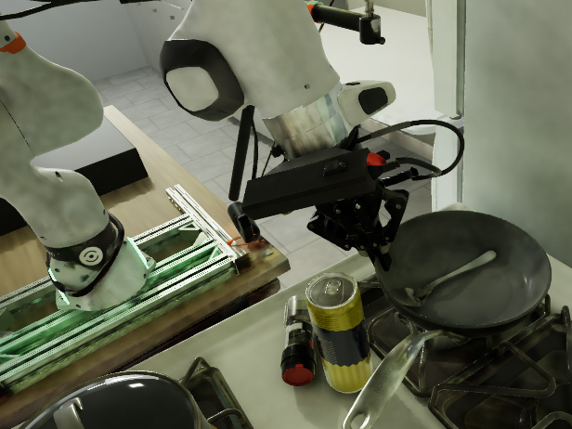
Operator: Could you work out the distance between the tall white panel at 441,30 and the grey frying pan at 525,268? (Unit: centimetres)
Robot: 38.4
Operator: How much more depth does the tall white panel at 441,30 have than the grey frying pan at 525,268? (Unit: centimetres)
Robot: 16.9
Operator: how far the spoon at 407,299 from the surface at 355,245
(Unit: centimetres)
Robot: 8.9
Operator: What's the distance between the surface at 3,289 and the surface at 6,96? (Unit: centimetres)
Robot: 55.4
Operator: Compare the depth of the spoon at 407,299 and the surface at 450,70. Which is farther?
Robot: surface at 450,70
